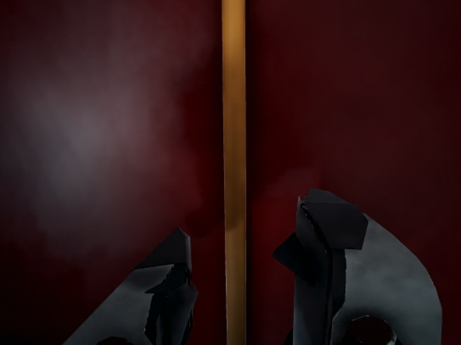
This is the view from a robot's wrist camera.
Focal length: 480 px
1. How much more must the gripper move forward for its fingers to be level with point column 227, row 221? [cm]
~1.0 centimetres.
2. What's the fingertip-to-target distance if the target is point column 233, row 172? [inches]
~0.9 inches.
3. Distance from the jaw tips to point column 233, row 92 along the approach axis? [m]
~0.010 metres.
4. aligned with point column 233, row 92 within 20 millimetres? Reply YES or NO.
NO.
